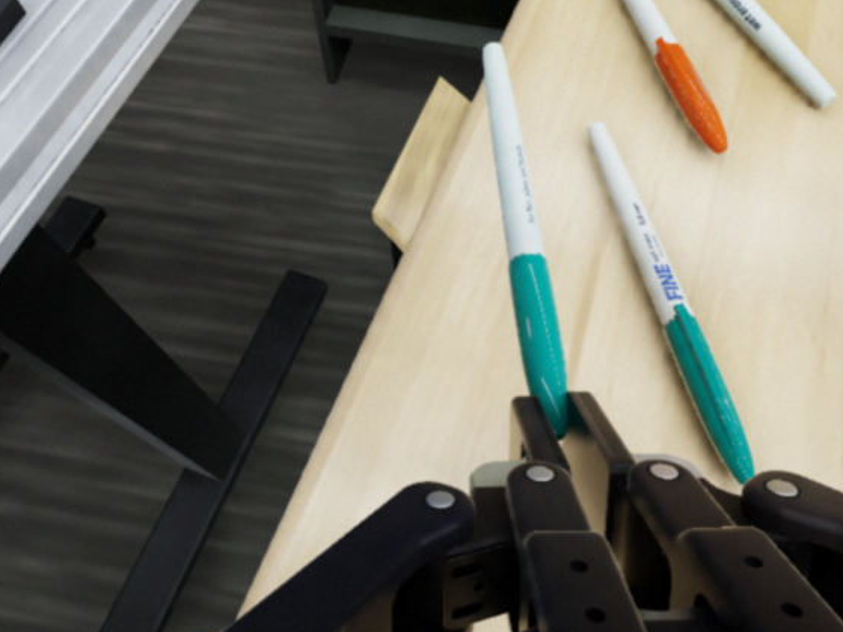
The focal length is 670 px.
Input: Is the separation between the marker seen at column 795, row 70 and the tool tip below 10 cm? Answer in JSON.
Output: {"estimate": false}
